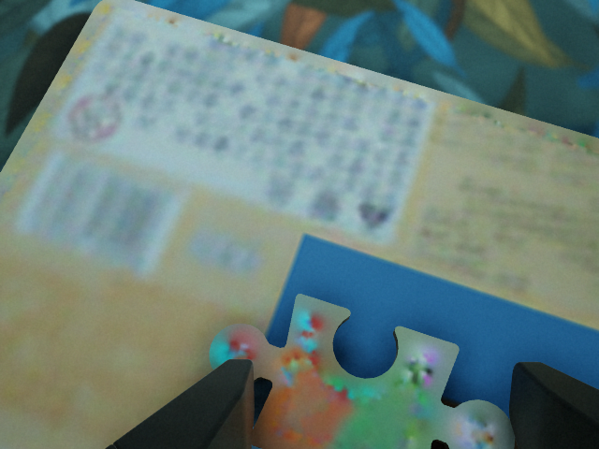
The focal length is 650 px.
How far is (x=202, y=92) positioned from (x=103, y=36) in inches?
1.07

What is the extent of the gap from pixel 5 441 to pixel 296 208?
0.224ft

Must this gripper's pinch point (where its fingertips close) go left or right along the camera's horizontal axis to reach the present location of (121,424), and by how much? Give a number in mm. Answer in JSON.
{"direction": "left", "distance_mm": 44}

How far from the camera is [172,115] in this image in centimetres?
13.8

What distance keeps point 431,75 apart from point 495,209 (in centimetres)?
3.7

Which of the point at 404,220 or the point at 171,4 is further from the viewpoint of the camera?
the point at 171,4

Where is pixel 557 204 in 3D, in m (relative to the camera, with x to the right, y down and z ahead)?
(0.052, -0.004, 0.131)

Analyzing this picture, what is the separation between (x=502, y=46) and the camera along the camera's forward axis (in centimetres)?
15.2

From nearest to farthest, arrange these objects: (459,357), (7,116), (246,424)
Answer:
(246,424), (459,357), (7,116)

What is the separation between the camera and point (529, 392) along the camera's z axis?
9.7cm

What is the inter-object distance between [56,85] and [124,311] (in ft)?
0.18

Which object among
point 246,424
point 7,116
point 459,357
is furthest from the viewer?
point 7,116

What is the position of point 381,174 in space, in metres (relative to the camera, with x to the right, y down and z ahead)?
(0.017, -0.010, 0.133)

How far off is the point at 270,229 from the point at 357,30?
0.06 metres

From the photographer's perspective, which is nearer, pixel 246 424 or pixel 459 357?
pixel 246 424

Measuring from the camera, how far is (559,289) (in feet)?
0.41

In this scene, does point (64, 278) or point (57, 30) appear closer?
point (64, 278)

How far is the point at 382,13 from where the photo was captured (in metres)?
0.15

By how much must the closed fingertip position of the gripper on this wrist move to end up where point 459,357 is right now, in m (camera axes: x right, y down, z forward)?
(0.017, -0.003, 0.013)

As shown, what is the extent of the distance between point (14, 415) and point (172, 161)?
0.06 m

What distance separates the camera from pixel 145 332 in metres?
0.12

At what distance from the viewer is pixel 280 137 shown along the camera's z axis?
0.14 metres

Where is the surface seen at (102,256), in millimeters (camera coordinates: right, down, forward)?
(-39, 6, 127)

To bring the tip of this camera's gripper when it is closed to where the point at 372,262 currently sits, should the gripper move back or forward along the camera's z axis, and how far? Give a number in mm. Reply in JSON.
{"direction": "forward", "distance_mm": 19}

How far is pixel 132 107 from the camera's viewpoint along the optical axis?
0.14 meters

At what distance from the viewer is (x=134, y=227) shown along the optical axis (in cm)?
12.9

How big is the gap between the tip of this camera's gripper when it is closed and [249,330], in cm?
2.3
